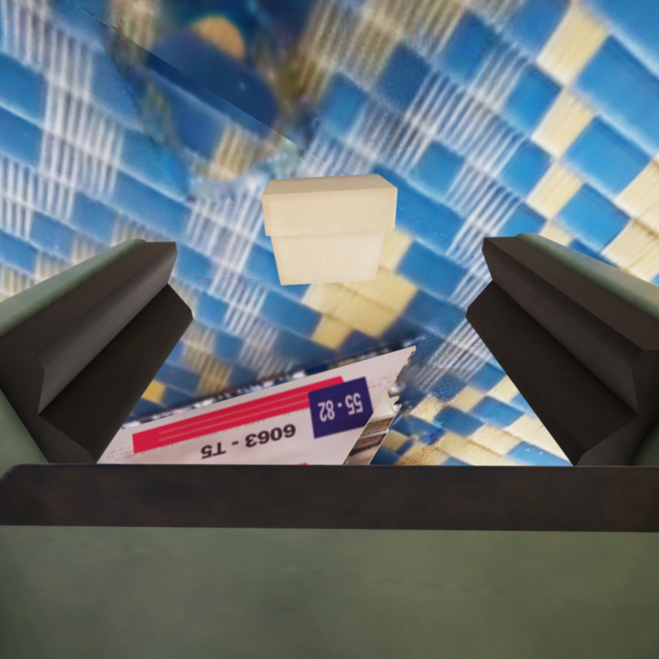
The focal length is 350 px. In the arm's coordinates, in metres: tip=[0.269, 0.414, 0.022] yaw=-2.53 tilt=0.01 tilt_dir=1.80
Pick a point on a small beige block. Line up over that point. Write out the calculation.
Small beige block: pixel (309, 247)
Spot straight below the gripper: (327, 232)
Offset right in the image ≈ -0.007 m
Offset up in the image ≈ -0.012 m
Image right, in the arm's axes = (cos(yaw), sin(yaw)) = (cos(-2.53), sin(-2.53)) = (-0.819, -0.574)
Image up, in the arm's axes = (-sin(yaw), cos(yaw)) = (0.574, -0.819)
Move = offset right × image right + offset up × image up = -0.007 × (-0.819, -0.574) + (-0.012) × (0.574, -0.819) = (-0.001, 0.014) m
Target = tip + move = (0.269, 0.414) + (-0.001, 0.014) = (0.268, 0.428) m
Distance to move = √((-0.001)² + 0.014²) = 0.014 m
Lined up already (within 0.02 m)? 0.014 < 0.02, so yes
